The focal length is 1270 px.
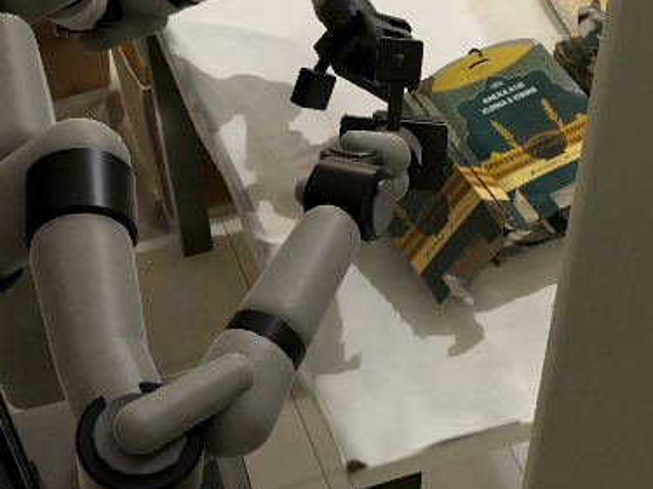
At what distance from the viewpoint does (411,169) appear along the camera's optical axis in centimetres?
115.0

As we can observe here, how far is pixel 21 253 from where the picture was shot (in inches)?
41.06

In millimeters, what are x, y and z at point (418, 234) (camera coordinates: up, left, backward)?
(11, -94, -1282)

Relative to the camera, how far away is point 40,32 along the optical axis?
8.043 feet

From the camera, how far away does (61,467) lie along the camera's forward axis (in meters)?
1.816

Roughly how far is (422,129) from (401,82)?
2.13 inches

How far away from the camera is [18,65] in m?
1.146

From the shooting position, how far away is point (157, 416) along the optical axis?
2.785 feet

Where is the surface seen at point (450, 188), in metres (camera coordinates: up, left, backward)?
(0.055, -0.123, -1.256)

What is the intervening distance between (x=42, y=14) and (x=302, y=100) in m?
0.296

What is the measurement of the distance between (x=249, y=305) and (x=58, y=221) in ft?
0.519

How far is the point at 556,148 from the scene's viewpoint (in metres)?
1.310

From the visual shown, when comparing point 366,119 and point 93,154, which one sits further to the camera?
point 366,119

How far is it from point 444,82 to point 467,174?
16.3 cm

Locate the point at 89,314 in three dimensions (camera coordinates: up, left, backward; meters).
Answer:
(-0.050, 0.171, -0.917)

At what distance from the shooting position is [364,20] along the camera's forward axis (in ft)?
4.345

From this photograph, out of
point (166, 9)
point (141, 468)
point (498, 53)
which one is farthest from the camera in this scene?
point (166, 9)

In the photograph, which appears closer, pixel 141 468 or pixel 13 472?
pixel 141 468

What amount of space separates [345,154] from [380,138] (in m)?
0.046

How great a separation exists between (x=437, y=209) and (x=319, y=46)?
8.89 inches

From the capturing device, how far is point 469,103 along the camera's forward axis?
1.354 meters

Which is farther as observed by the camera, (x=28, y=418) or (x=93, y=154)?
(x=28, y=418)

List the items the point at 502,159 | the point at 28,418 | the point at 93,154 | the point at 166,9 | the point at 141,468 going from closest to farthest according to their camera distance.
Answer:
the point at 141,468 → the point at 93,154 → the point at 502,159 → the point at 166,9 → the point at 28,418
